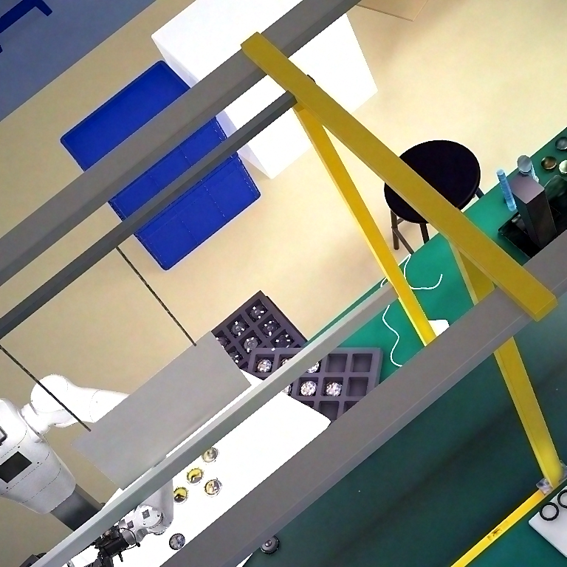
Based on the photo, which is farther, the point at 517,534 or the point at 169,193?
the point at 517,534

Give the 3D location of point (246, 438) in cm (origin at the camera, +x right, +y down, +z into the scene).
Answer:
(-10.7, 45.3, 373.9)

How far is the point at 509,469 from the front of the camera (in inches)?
137.11

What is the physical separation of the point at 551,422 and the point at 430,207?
1292mm

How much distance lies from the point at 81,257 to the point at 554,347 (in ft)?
5.104

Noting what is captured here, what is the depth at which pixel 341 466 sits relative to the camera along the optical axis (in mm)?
2246

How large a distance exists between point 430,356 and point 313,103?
0.652 m

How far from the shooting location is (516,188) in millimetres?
3641

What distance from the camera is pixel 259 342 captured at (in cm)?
407.4

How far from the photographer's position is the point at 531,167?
364.6 cm

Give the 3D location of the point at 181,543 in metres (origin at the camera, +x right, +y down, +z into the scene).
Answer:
(-0.293, 0.744, 3.659)

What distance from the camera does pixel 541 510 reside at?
3.358m

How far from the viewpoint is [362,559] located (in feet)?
11.444

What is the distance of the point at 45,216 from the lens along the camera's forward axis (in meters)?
2.780

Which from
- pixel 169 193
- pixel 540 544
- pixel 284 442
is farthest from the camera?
pixel 284 442

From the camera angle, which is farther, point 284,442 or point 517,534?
point 284,442

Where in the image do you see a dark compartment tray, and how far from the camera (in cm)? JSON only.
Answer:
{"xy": [241, 311], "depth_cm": 413.3}

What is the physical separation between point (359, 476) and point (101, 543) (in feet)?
2.443
